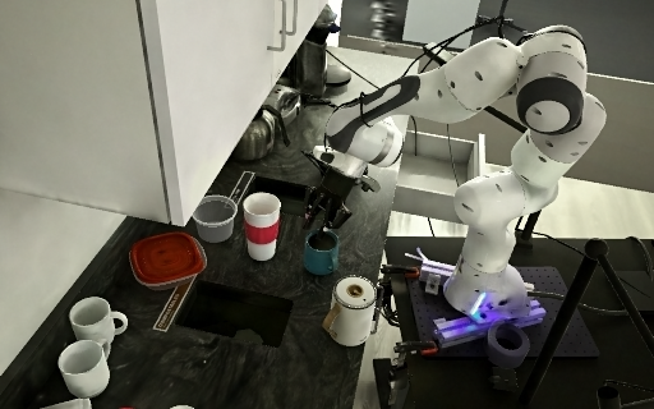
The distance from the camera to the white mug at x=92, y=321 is 116.8 centimeters.
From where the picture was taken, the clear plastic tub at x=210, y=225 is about 136.2 centimeters away.
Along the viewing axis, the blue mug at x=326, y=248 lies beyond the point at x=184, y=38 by 71.8 centimeters.
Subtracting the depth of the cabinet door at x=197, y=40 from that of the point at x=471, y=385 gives 58.3 centimeters.
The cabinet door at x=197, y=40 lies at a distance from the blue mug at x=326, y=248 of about 77.2 centimeters.
